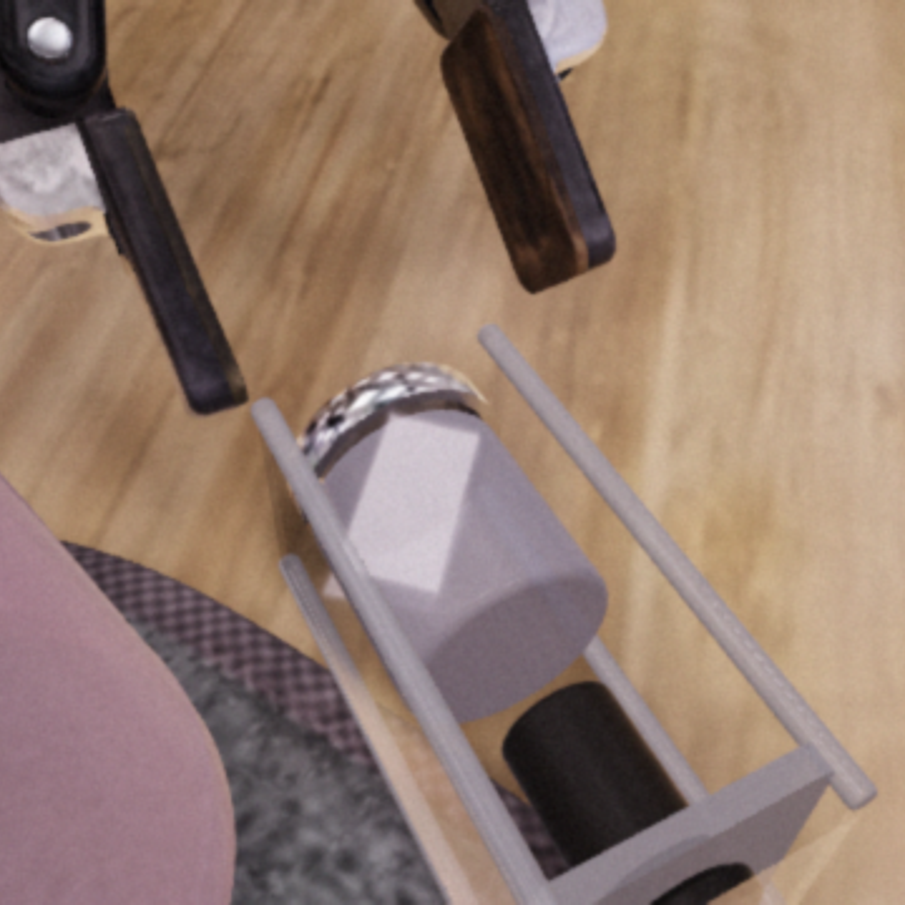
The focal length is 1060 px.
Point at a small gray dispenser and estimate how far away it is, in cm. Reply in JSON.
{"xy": [418, 581], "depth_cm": 11.7}
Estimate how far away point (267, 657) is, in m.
0.152
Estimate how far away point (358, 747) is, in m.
0.143
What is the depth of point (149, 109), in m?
0.243
